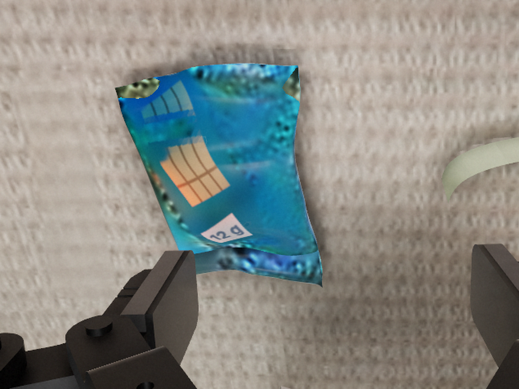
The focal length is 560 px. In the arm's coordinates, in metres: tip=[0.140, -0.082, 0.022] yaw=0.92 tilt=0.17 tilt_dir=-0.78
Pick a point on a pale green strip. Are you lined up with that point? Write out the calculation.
Pale green strip: at (489, 154)
Going straight down, the gripper lands at: (332, 170)
Gap right in the picture ≈ 0.056 m
Gap up in the picture ≈ 0.010 m
Picture right, in the arm's axes = (cos(yaw), sin(yaw)) = (cos(0.92), sin(0.92)) = (0.606, 0.796)
Picture up, in the arm's axes = (-sin(yaw), cos(yaw)) = (-0.796, 0.606)
Move = gap right · picture right + gap up · picture up = 0.056 · (0.606, 0.796) + 0.010 · (-0.796, 0.606) = (0.026, 0.051) m
Goal = tip + move = (0.140, -0.082) + (0.026, 0.051) = (0.166, -0.031) m
Length of the move = √(0.026² + 0.051²) = 0.057 m
Lined up (within 0.02 m)? 0.057 ≥ 0.02, so no
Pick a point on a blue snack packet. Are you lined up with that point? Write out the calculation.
Blue snack packet: at (224, 204)
Going straight down, the gripper lands at: (332, 170)
Gap right in the picture ≈ -0.040 m
Gap up in the picture ≈ -0.004 m
Picture right, in the arm's axes = (cos(yaw), sin(yaw)) = (cos(0.92), sin(0.92)) = (0.606, 0.796)
Picture up, in the arm's axes = (-sin(yaw), cos(yaw)) = (-0.796, 0.606)
Move = gap right · picture right + gap up · picture up = -0.040 · (0.606, 0.796) + (-0.004) · (-0.796, 0.606) = (-0.021, -0.034) m
Goal = tip + move = (0.140, -0.082) + (-0.021, -0.034) = (0.119, -0.116) m
Length of the move = √((-0.021)² + (-0.034)²) = 0.040 m
Lined up (within 0.02 m)? 0.040 ≥ 0.02, so no
